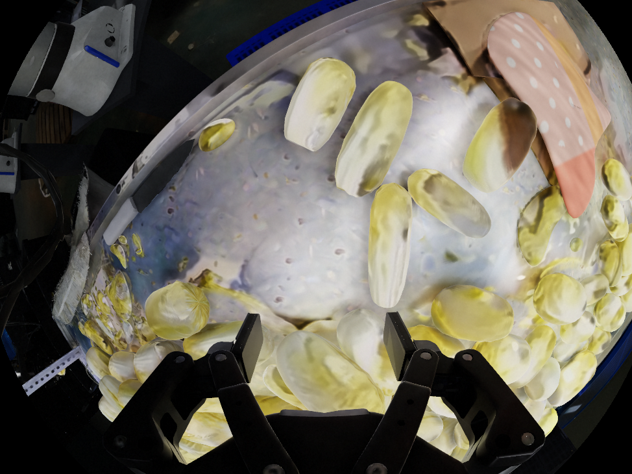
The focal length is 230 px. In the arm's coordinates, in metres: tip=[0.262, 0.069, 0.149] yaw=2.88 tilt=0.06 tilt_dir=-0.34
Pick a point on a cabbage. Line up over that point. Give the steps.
Cabbage: at (382, 232)
Where the gripper would land: (329, 256)
Gap right in the picture ≈ 0.050 m
Gap up in the picture ≈ 0.037 m
Picture right, in the arm's axes = (cos(yaw), sin(yaw)) = (cos(2.88), sin(2.88)) = (-0.966, 0.259)
Picture up, in the arm's axes = (-sin(yaw), cos(yaw)) = (-0.259, -0.966)
Move = gap right × picture right + gap up × picture up = 0.050 × (-0.966, 0.259) + 0.037 × (-0.259, -0.966) = (-0.058, -0.023) m
Goal = tip + move = (0.262, 0.069) + (-0.058, -0.023) = (0.204, 0.046) m
Distance to move = √((-0.058)² + (-0.023)²) = 0.062 m
Already lined up (within 0.02 m)? 0.062 ≥ 0.02, so no
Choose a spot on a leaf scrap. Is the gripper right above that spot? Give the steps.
Leaf scrap: at (217, 132)
Where the gripper would land: (329, 256)
Gap right in the picture ≈ -0.125 m
Gap up in the picture ≈ 0.142 m
Picture right, in the arm's axes = (cos(yaw), sin(yaw)) = (cos(2.88), sin(2.88)) = (-0.966, 0.259)
Picture up, in the arm's axes = (-sin(yaw), cos(yaw)) = (-0.259, -0.966)
Move = gap right × picture right + gap up × picture up = -0.125 × (-0.966, 0.259) + 0.142 × (-0.259, -0.966) = (0.084, -0.170) m
Goal = tip + move = (0.262, 0.069) + (0.084, -0.170) = (0.346, -0.101) m
Distance to move = √(0.084² + (-0.170)²) = 0.190 m
Lined up (within 0.02 m)? 0.190 ≥ 0.02, so no
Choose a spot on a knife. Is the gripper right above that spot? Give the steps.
Knife: at (133, 204)
Where the gripper would land: (329, 256)
Gap right in the picture ≈ -0.268 m
Gap up in the picture ≈ 0.064 m
Picture right, in the arm's axes = (cos(yaw), sin(yaw)) = (cos(2.88), sin(2.88)) = (-0.966, 0.259)
Picture up, in the arm's axes = (-sin(yaw), cos(yaw)) = (-0.259, -0.966)
Move = gap right × picture right + gap up × picture up = -0.268 × (-0.966, 0.259) + 0.064 × (-0.259, -0.966) = (0.242, -0.131) m
Goal = tip + move = (0.262, 0.069) + (0.242, -0.131) = (0.504, -0.062) m
Distance to move = √(0.242² + (-0.131)²) = 0.275 m
Lined up (within 0.02 m)? 0.275 ≥ 0.02, so no
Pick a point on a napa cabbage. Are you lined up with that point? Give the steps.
Napa cabbage: at (555, 289)
Where the gripper would land: (329, 256)
Gap right in the picture ≈ 0.319 m
Gap up in the picture ≈ -0.042 m
Picture right, in the arm's axes = (cos(yaw), sin(yaw)) = (cos(2.88), sin(2.88)) = (-0.966, 0.259)
Picture up, in the arm's axes = (-sin(yaw), cos(yaw)) = (-0.259, -0.966)
Move = gap right × picture right + gap up × picture up = 0.319 × (-0.966, 0.259) + (-0.042) × (-0.259, -0.966) = (-0.297, 0.123) m
Goal = tip + move = (0.262, 0.069) + (-0.297, 0.123) = (-0.035, 0.192) m
Distance to move = √((-0.297)² + 0.123²) = 0.321 m
Lined up (within 0.02 m)? 0.321 ≥ 0.02, so no
